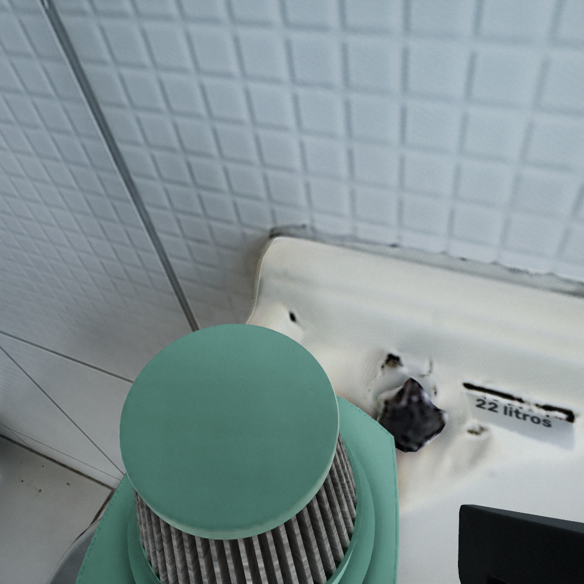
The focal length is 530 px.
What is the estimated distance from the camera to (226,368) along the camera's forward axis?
0.122 m

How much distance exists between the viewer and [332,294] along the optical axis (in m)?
0.241

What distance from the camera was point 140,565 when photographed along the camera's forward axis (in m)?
0.171

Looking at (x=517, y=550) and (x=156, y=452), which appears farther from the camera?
(x=156, y=452)

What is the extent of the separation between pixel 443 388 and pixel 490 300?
43 mm

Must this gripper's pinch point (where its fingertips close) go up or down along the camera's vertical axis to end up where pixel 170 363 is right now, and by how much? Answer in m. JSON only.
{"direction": "up", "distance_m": 0.033}

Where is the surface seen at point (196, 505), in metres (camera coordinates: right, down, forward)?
(-0.019, 0.042, 0.104)

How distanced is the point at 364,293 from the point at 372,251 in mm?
19

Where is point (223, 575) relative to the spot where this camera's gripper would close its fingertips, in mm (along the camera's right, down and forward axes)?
(-4, 18, 22)

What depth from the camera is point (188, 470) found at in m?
0.108

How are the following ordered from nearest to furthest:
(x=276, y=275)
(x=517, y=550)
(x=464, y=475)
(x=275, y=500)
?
(x=517, y=550), (x=275, y=500), (x=464, y=475), (x=276, y=275)

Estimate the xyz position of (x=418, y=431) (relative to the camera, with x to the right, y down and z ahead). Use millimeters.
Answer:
(49, 55, 208)

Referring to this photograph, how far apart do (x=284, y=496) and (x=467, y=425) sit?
132 mm

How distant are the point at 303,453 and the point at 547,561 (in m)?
0.052

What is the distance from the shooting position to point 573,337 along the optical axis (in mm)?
201

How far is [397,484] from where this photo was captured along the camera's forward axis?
19.7 centimetres

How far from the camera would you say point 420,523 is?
0.682 ft

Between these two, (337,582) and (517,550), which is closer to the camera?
(517,550)

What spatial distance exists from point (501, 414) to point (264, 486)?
0.142m

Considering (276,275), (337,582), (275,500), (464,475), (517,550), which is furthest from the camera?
(276,275)

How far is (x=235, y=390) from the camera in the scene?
0.119 m

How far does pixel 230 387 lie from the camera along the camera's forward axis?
119 millimetres

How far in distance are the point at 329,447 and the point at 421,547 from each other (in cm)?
13.4

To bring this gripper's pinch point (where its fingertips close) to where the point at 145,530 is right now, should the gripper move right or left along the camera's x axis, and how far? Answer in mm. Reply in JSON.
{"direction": "left", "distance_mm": 25}

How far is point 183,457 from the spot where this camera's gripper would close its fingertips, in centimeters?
1.9

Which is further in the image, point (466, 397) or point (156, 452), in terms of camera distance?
point (466, 397)

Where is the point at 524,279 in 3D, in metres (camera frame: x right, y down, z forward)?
(0.090, -0.005, 0.206)
